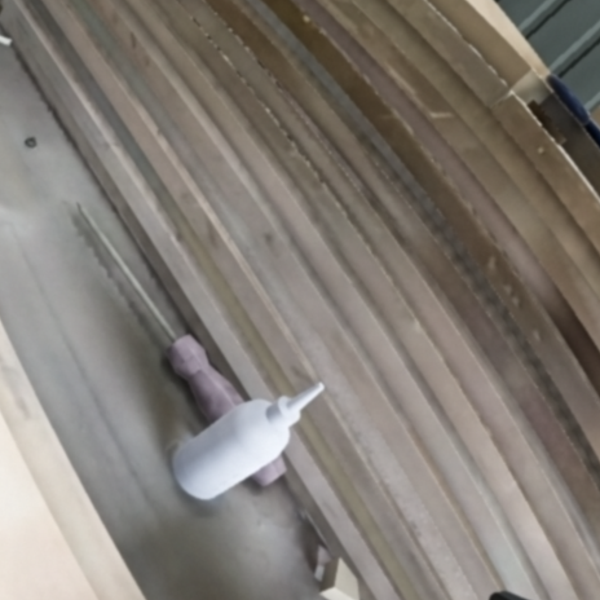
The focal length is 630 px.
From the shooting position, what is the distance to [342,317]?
41.2cm

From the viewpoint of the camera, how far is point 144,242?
486mm

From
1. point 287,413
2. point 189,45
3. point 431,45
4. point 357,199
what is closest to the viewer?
point 287,413

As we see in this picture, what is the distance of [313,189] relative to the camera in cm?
43.1

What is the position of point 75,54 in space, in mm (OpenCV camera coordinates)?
(-195, -225, 510)

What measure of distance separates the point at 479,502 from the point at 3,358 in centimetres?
29.8

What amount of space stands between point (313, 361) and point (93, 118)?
273mm

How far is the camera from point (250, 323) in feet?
1.46

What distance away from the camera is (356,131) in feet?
1.42

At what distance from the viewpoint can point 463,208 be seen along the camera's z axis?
0.38 meters

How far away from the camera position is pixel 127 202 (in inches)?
18.82

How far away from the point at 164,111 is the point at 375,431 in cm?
28.6

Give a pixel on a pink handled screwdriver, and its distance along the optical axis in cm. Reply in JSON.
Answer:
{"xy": [212, 388], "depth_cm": 41.1}

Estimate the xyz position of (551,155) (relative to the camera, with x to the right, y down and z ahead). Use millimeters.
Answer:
(141, -80, 325)

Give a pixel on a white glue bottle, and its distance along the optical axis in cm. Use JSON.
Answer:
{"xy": [212, 451], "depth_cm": 35.2}

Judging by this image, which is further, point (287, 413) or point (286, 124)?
point (286, 124)

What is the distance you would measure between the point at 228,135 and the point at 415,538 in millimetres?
313

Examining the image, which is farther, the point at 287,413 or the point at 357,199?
the point at 357,199

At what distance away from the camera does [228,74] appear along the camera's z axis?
46.0cm
